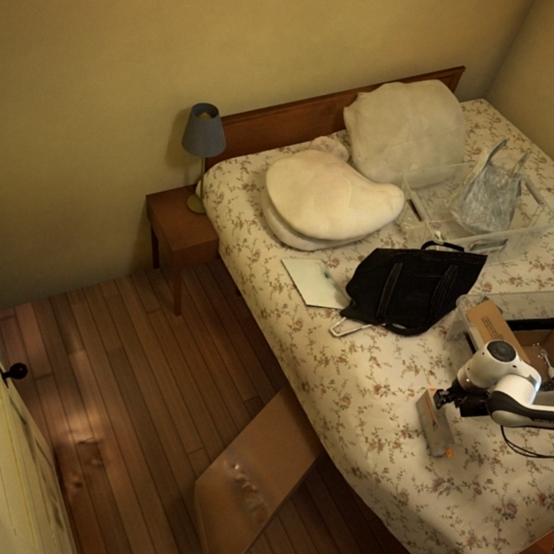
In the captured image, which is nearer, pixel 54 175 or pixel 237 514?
pixel 237 514

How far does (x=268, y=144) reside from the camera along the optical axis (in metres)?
2.57

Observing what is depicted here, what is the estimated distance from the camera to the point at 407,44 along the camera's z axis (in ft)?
8.30

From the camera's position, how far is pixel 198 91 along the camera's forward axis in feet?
7.20

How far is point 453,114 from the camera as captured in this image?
8.515ft

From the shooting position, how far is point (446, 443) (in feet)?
5.41

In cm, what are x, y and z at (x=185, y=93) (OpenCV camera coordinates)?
(-36.9, -74.1, 217.2)

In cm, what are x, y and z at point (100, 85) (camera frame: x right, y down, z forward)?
(-64.8, -70.4, 197.5)

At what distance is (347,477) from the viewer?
1915 millimetres

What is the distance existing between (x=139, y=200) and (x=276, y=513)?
1485mm

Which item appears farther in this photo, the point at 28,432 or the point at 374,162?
the point at 374,162

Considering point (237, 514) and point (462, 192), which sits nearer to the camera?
point (237, 514)

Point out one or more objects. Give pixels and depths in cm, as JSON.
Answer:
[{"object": "bedside lamp", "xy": [201, 128], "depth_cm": 209.5}, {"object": "long box", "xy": [439, 435], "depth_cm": 168.1}, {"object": "grey plastic bag", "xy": [477, 202], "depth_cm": 221.8}, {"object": "black bag", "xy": [403, 296], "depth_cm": 192.2}, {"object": "white pillow", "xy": [310, 206], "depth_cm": 206.0}]

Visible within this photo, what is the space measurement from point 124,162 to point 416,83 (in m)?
1.40

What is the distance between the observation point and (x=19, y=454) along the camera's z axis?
1470mm

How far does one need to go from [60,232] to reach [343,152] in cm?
132.6

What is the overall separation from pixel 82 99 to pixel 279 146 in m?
0.97

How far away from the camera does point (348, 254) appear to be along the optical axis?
2226 mm
